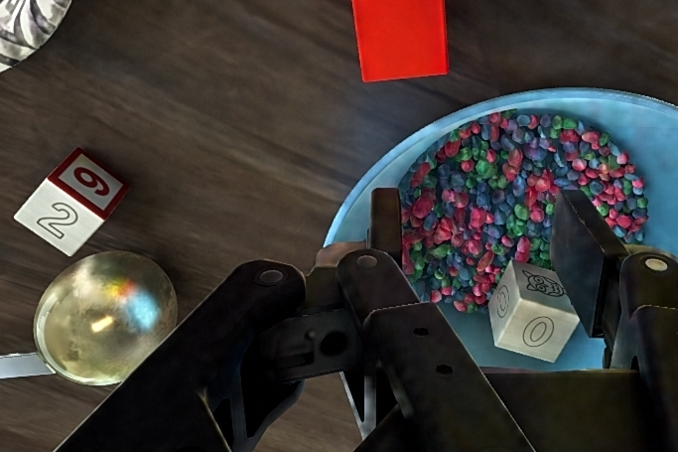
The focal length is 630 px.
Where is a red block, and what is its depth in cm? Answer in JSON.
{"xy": [400, 13], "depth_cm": 19.8}
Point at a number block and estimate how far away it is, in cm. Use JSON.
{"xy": [76, 194], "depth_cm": 27.1}
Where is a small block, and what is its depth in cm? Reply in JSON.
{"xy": [527, 327], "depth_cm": 28.1}
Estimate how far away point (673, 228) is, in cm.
27.6
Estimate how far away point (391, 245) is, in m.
0.14
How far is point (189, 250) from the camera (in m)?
0.32
